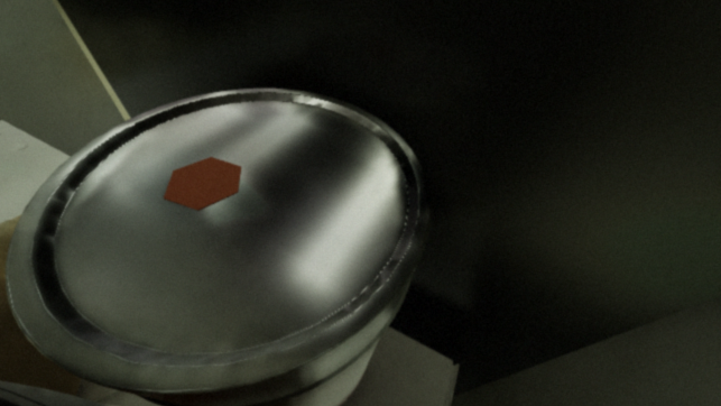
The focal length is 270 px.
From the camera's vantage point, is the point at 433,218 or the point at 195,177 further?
the point at 433,218

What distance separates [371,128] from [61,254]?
77 millimetres

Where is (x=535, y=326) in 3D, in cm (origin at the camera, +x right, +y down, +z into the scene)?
(9.6, 6.7, 14.6)

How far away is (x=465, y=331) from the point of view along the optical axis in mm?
185

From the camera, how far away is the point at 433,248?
139 millimetres

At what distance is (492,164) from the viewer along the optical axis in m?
0.092

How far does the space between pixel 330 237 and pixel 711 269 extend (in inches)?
4.80

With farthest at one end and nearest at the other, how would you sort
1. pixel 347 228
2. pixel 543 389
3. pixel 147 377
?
pixel 543 389 → pixel 347 228 → pixel 147 377

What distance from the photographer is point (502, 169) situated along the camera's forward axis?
0.299 feet

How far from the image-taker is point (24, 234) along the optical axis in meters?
0.057

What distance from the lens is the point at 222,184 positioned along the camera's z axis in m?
0.070

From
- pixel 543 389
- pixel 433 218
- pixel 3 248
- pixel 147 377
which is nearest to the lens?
pixel 147 377

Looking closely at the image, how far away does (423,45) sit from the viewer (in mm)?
76

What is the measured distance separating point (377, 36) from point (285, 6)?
0.109 feet

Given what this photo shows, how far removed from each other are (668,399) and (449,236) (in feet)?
0.335

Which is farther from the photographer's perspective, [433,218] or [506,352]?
[506,352]

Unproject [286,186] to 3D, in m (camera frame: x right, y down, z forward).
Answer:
(-0.018, -0.005, 0.071)

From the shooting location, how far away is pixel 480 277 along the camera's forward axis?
0.138m

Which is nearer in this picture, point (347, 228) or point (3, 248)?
point (347, 228)

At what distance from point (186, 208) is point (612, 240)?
5.14 inches

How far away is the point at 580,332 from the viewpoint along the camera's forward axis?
0.132 meters

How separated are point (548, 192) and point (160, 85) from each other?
0.191 meters

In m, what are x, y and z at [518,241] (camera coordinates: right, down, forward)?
(0.066, 0.016, 0.110)
